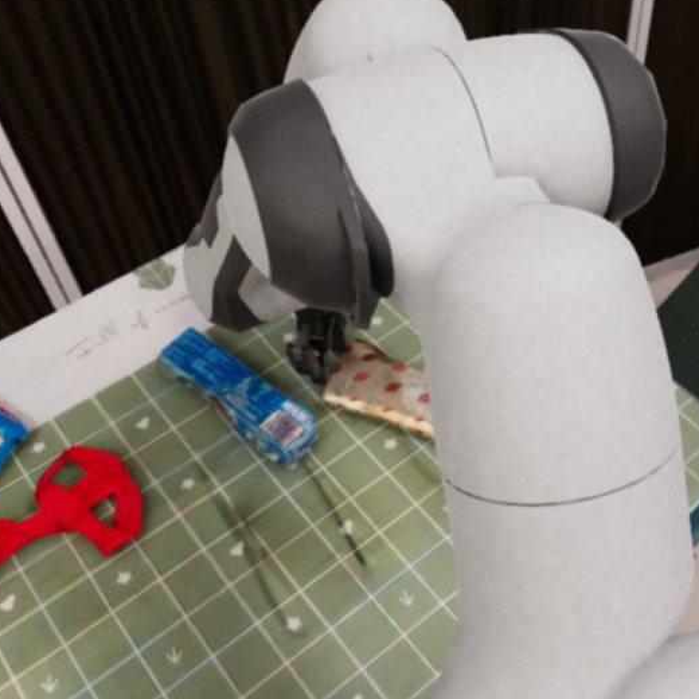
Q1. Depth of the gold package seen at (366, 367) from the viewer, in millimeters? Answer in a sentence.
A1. Relative to the camera, the gold package seen at (366, 367) sits at a depth of 1070 mm.

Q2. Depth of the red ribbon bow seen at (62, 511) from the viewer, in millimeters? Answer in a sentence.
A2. Relative to the camera, the red ribbon bow seen at (62, 511) sits at a depth of 1008 mm.

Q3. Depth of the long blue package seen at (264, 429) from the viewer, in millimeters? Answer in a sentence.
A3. Relative to the camera, the long blue package seen at (264, 429) sits at a depth of 1018 mm.

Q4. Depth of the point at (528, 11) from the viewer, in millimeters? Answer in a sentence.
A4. Relative to the camera, the point at (528, 11) sits at a depth of 1419 mm.

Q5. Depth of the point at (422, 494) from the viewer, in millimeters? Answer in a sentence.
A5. Relative to the camera, the point at (422, 494) sits at a depth of 989 mm.

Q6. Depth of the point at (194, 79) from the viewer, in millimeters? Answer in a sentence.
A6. Relative to the camera, the point at (194, 79) sits at a depth of 1347 mm.

